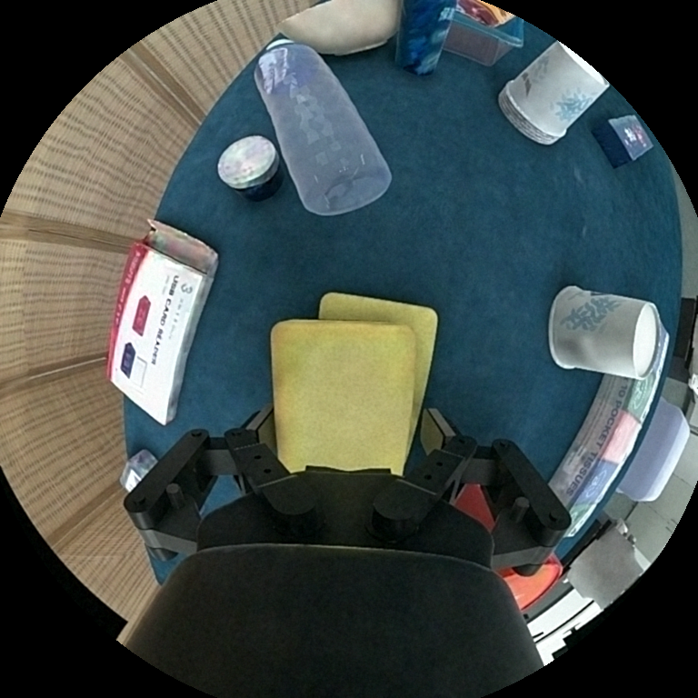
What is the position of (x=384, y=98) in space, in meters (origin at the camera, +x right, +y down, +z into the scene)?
(0.030, -0.212, 0.142)

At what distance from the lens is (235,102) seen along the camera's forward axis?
0.464 ft

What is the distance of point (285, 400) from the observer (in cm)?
12.7

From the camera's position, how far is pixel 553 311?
167 mm

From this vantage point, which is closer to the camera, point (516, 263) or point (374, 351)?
point (374, 351)

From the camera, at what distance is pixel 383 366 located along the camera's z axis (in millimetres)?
123

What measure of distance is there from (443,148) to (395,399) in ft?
0.631

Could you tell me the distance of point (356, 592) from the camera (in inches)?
0.76

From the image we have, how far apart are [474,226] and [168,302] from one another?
235mm

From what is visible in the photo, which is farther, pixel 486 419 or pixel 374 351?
pixel 486 419

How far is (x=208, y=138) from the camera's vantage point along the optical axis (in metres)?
0.149

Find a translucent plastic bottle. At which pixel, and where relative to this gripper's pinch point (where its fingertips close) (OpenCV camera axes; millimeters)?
(326,142), offset (-13, -149, -50)

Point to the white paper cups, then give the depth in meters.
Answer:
[536, 130], 0.127 meters

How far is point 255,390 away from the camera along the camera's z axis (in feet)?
0.605

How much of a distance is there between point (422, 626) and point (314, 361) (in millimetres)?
113

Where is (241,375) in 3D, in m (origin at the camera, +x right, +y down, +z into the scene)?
(-0.082, 0.020, 0.183)

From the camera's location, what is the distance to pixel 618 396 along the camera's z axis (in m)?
0.154

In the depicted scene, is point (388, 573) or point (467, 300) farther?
point (467, 300)

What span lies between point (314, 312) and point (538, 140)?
27.3cm
